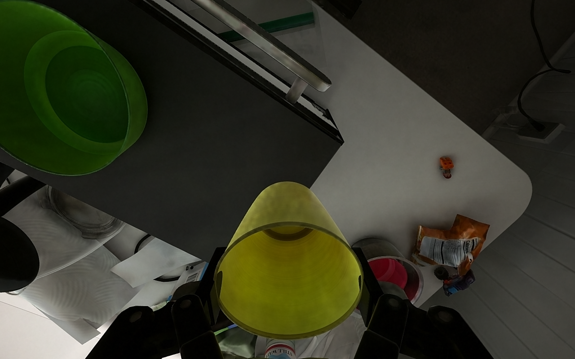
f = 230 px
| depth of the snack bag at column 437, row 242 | 46.5 cm |
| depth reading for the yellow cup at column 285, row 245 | 19.8 cm |
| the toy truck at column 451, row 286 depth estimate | 49.8 cm |
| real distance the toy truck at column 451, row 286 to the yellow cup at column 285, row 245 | 49.6 cm |
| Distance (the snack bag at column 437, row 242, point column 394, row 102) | 29.3 cm |
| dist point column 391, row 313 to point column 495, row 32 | 145.7 cm |
